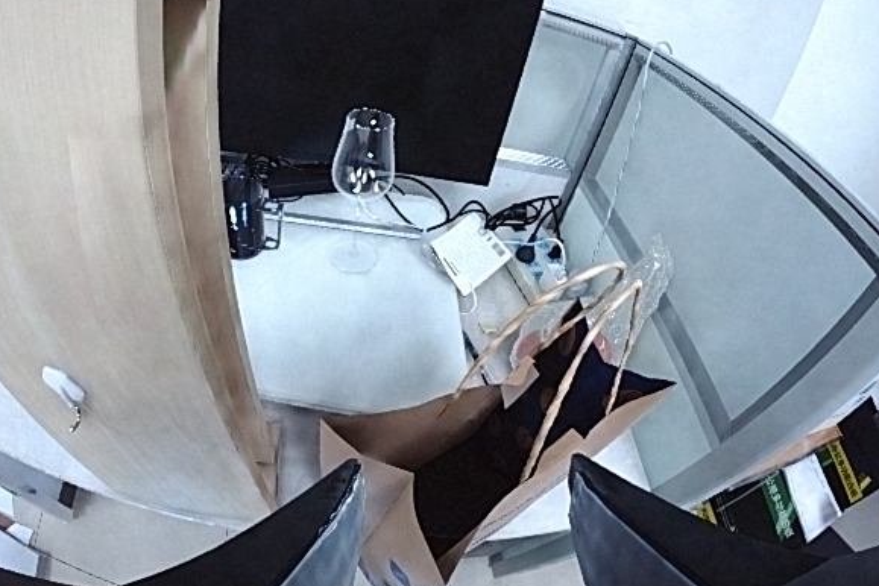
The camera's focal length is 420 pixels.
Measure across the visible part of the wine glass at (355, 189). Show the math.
True span: about 6.2 cm
Endpoints: (337, 189), (386, 191)
Apparent span = sqrt((386 - 337)^2 + (191 - 189)^2) = 49 px
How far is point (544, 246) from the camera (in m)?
0.787
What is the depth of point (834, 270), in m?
0.282
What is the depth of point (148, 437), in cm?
20.6
